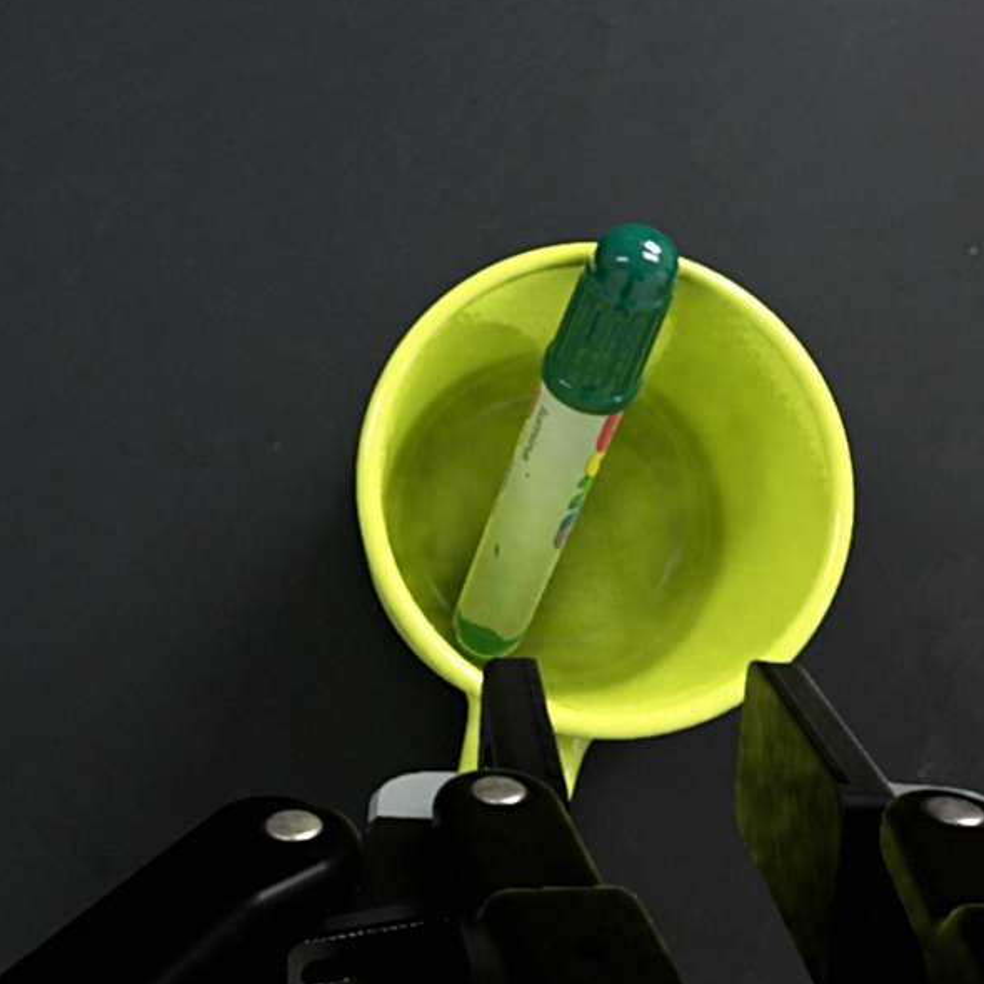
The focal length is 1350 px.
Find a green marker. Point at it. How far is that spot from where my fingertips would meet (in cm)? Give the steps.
Where the fingertips would meet: pixel (634, 730), depth: about 16.8 cm
Green marker: pixel (556, 499), depth: about 26.2 cm
Forward = object depth - fingertip depth = 26.2 - 16.8 = 9.4 cm
Right of the fingertips: about 0.3 cm
Down from the fingertips: about -1.9 cm
Straight-line distance = sqrt(forward^2 + right^2 + down^2) = sqrt(9.4^2 + 0.3^2 + (-1.9)^2) = 9.6 cm
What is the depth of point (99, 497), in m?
0.33
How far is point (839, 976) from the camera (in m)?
0.13
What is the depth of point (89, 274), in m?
0.34
